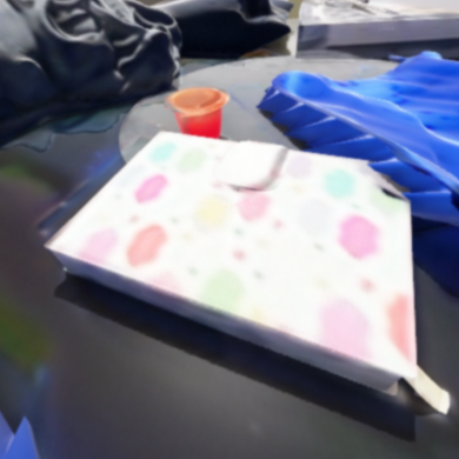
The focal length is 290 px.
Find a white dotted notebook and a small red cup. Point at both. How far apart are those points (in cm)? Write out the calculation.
White dotted notebook: at (223, 226), depth: about 13.1 cm
Small red cup: at (186, 105), depth: about 23.4 cm
Difference in the image plane: about 9.7 cm
Depth difference = 23.4 - 13.1 = 10.3 cm
Straight-line distance = sqrt(difference in the image plane^2 + depth difference^2) = sqrt(9.7^2 + 10.3^2) = 14.1 cm
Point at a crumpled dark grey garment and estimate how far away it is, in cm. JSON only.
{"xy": [22, 52], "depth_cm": 27.0}
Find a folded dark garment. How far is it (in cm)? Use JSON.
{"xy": [206, 34], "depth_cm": 41.2}
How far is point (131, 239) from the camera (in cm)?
13.0
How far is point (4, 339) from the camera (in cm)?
12.2
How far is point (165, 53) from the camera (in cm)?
29.8
